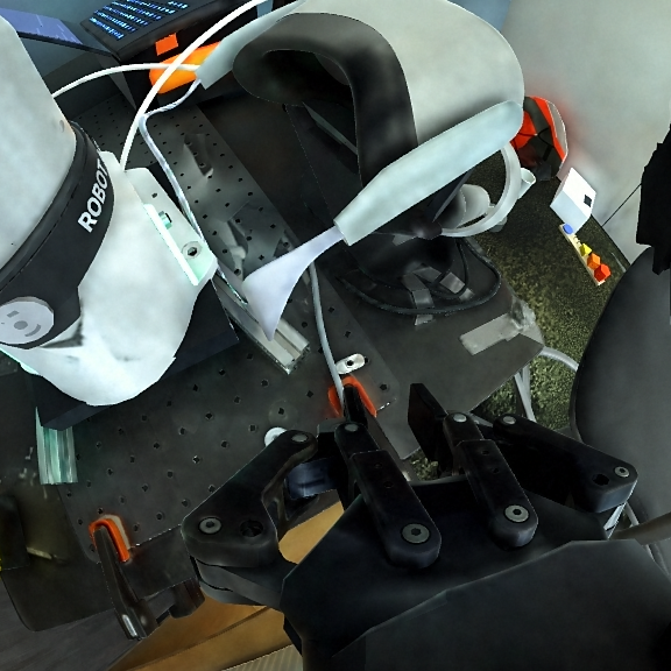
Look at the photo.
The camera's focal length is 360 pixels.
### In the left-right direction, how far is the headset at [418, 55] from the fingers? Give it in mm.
right 17

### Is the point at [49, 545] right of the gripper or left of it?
left

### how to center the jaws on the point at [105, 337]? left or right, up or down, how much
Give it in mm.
left 150 and up 28

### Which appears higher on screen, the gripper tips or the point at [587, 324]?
the point at [587, 324]

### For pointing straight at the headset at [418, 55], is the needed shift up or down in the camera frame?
up

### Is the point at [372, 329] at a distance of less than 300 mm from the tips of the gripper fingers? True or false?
true

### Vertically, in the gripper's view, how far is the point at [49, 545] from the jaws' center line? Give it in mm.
down 174

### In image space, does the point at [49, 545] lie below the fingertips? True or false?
true

